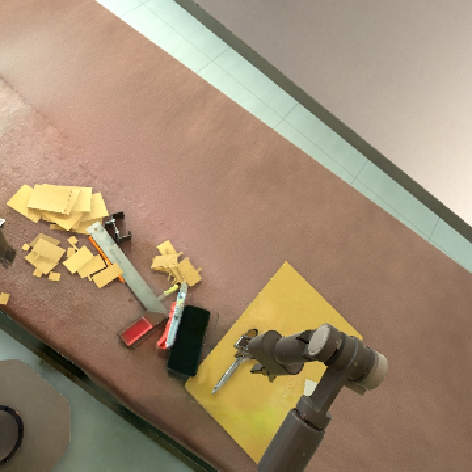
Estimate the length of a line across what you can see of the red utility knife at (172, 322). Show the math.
Actual span ≈ 16.6 cm
Opposite edges: (162, 349), (187, 286)
Span in the image = √((187 − 162)² + (349 − 286)²) = 68 px
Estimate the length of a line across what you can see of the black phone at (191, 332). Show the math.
Actual span ≈ 16.0 cm
Opposite edges: (179, 373), (199, 308)
Span in the image = √((199 − 179)² + (373 − 308)²) = 68 px
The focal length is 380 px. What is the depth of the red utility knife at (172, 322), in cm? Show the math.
Distance = focal length × actual span / span in the image = 380 × 16.6 / 68 = 92.8 cm
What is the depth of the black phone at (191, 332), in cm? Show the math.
Distance = focal length × actual span / span in the image = 380 × 16.0 / 68 = 89.4 cm
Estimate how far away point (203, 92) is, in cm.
125.1
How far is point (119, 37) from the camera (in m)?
1.243
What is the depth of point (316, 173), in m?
1.250
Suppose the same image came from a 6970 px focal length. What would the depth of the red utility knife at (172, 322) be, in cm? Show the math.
Distance = focal length × actual span / span in the image = 6970 × 16.6 / 68 = 1701.5 cm
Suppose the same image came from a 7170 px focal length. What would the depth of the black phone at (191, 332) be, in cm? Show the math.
Distance = focal length × actual span / span in the image = 7170 × 16.0 / 68 = 1687.1 cm
